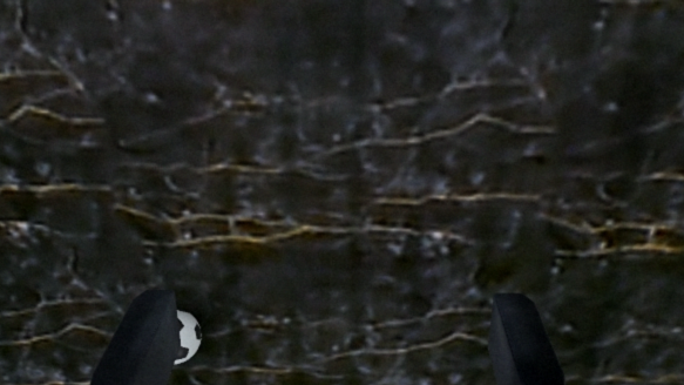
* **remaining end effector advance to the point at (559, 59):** 24 cm
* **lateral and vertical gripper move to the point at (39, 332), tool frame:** 21 cm to the left, then 16 cm down
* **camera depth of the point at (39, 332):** 47 cm
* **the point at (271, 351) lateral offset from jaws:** 5 cm to the left
